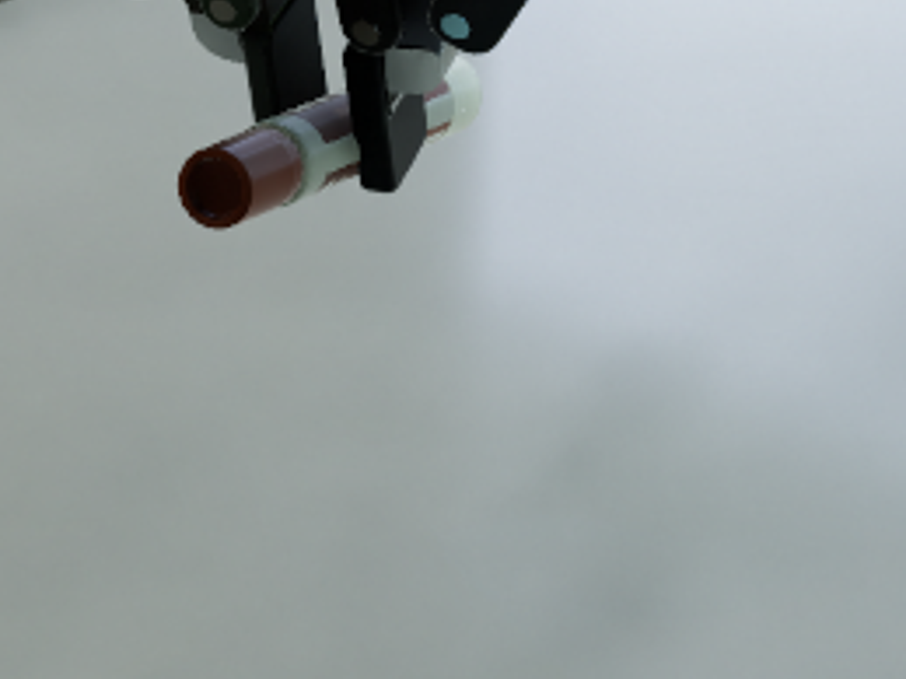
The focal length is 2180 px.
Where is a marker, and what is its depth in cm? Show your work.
Pixel: (320, 145)
Edges: (297, 108), (332, 184)
Apparent span = √((332 − 297)² + (184 − 108)²) = 84 px
Physical span ≈ 1.6 cm
Depth = focal length × physical span ÷ apparent span = 2180 × 1.6 ÷ 84 = 41.5 cm
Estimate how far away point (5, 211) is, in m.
0.598
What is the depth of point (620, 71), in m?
0.659
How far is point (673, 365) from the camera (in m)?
0.512
